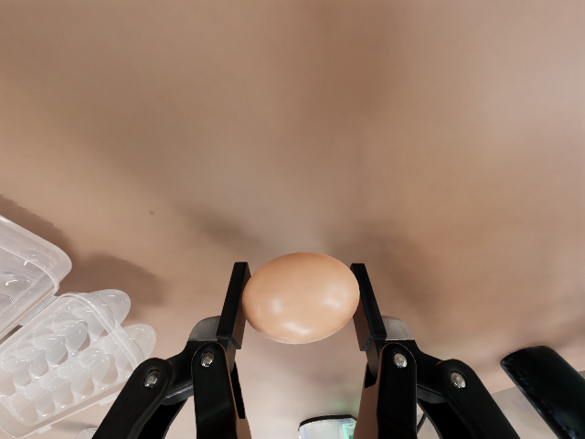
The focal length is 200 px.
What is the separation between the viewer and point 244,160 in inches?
6.14

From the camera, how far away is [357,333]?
0.327 ft

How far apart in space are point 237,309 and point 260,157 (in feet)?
0.363

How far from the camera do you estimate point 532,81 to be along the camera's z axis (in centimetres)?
13.8

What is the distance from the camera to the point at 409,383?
68 millimetres

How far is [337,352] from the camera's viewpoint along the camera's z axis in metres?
0.345

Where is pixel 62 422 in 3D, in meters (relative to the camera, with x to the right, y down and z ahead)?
(-0.532, 0.468, 0.457)

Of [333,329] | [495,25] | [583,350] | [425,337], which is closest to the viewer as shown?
[333,329]

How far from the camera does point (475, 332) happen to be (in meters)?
0.334

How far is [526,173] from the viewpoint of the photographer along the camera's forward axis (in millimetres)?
176

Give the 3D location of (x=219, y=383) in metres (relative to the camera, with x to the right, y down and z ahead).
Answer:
(-0.025, 0.057, 0.068)

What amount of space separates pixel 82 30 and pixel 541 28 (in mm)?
273

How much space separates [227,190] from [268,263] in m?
0.094

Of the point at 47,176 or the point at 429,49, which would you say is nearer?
the point at 429,49

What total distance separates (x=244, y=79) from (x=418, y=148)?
140 mm

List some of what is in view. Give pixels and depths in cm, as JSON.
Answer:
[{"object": "brown egg", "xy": [300, 315], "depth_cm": 8.2}]

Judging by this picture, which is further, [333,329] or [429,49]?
[429,49]

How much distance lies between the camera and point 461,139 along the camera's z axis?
0.157 m
